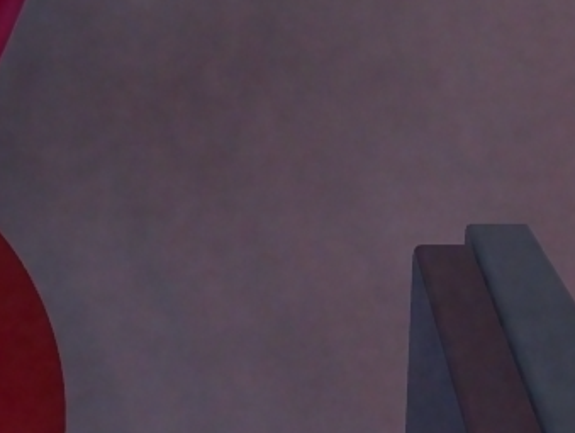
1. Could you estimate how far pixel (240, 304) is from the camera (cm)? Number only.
32.8
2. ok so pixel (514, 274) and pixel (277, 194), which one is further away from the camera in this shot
pixel (277, 194)
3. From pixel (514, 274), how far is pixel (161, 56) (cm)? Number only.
24.6
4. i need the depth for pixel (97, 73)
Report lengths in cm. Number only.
31.9
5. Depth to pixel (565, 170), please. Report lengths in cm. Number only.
32.5
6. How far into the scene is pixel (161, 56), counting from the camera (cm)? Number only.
31.9
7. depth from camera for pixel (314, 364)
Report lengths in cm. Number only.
33.1
